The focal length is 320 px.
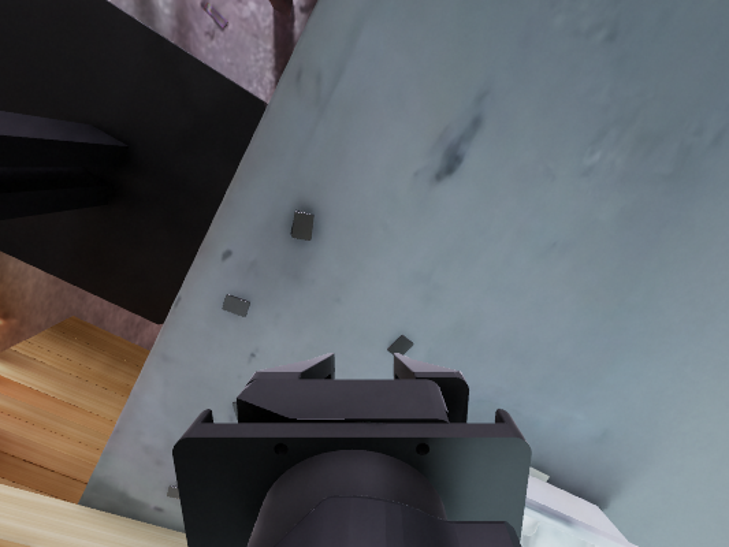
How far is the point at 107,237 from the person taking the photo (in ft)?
2.54

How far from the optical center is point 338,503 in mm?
68

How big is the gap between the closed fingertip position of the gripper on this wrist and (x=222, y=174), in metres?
0.68

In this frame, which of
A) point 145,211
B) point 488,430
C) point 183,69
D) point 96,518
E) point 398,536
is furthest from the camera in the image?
point 145,211

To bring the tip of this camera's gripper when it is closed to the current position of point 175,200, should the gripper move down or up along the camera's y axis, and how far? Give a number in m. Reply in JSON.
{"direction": "up", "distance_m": 0.219}

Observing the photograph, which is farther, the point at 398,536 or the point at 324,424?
the point at 324,424

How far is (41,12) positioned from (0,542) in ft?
2.83

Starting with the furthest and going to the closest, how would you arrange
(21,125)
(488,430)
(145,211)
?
(145,211) → (21,125) → (488,430)

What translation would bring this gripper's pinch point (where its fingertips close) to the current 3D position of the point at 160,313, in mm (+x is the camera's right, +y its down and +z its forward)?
(-511, 48, 638)

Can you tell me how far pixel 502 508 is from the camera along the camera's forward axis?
0.10 metres

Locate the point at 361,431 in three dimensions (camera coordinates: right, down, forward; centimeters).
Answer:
(-0.1, 4.5, 9.3)

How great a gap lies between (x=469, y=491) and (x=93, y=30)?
0.95 m

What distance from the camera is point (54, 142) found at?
54.6cm

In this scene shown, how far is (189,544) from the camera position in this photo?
10.1 centimetres

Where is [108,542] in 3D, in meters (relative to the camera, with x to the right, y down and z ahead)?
(-0.229, 0.242, 0.299)

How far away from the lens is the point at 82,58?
66.2 centimetres

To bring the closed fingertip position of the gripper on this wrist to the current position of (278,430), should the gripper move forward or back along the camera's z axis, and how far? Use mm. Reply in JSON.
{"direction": "back", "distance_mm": 103}

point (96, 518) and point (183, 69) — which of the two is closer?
point (96, 518)

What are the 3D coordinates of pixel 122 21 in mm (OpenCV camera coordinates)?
(-466, -486, 643)

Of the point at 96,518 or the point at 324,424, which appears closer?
the point at 324,424

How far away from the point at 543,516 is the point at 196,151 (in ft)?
2.70

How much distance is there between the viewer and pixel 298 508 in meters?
0.08

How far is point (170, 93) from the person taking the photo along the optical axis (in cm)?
68.2

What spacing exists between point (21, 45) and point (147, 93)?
0.24 meters

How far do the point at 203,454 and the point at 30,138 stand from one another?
2.187 ft

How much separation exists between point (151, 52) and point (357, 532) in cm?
87.8

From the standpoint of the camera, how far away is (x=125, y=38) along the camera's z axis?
2.140ft
